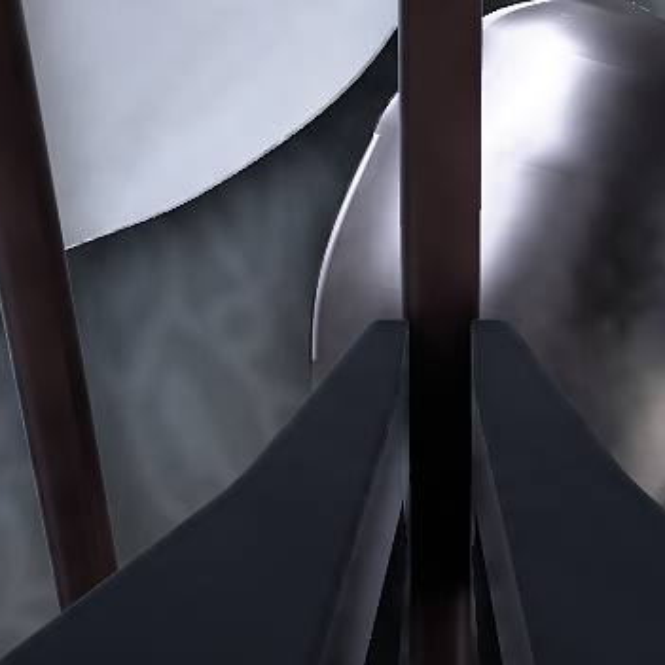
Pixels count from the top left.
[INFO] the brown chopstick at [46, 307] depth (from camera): 10.8 centimeters
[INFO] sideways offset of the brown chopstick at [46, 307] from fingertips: 3.3 centimeters to the left
